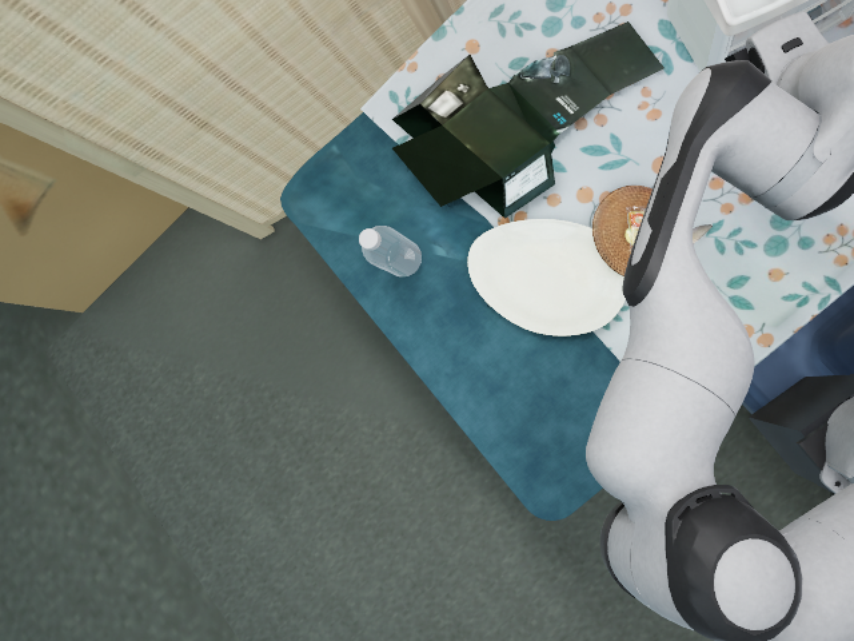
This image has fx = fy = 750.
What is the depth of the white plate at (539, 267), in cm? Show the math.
True size ≈ 18.5 cm
Edges: (547, 219), (547, 335)
Size in the image = 335 - 219 = 116 px
Depth = focal length · true size / size in the image = 750 · 18.5 / 116 = 119.6 cm
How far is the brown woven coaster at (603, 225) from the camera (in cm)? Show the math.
True size ≈ 12.7 cm
Edges: (604, 260), (628, 185)
Size in the image = √((628 - 604)² + (260 - 185)²) = 79 px
Depth = focal length · true size / size in the image = 750 · 12.7 / 79 = 120.6 cm
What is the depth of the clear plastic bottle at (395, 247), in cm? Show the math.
True size ≈ 6.1 cm
Edges: (383, 269), (402, 235)
Size in the image = √((402 - 383)² + (269 - 235)²) = 39 px
Depth = focal length · true size / size in the image = 750 · 6.1 / 39 = 117.3 cm
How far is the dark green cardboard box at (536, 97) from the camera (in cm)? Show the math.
True size ≈ 41.7 cm
Edges: (427, 190), (627, 21)
Size in the image = √((627 - 427)² + (190 - 21)²) = 262 px
Depth = focal length · true size / size in the image = 750 · 41.7 / 262 = 119.4 cm
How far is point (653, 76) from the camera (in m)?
1.182
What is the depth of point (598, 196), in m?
1.189
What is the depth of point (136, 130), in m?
1.434
